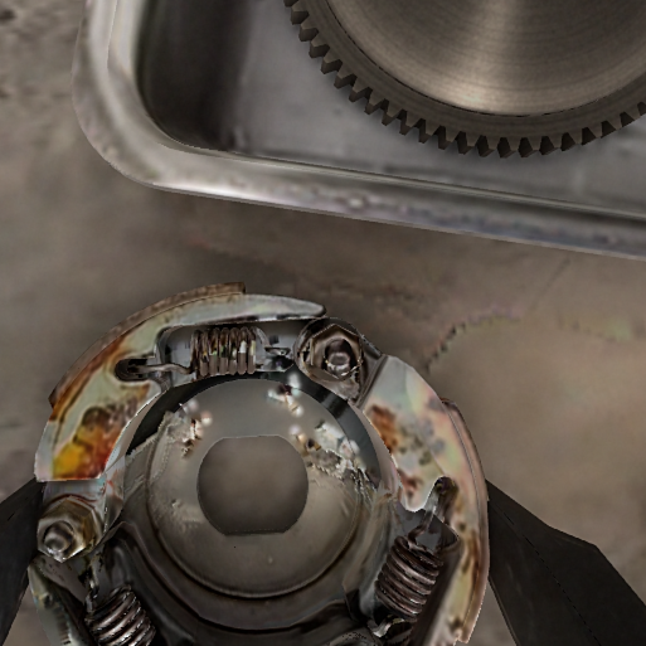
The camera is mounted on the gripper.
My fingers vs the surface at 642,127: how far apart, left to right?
105 mm to the right
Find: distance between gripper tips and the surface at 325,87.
100 mm
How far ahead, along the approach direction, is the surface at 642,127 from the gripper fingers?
28 mm
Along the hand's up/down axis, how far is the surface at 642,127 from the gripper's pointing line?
82 mm up
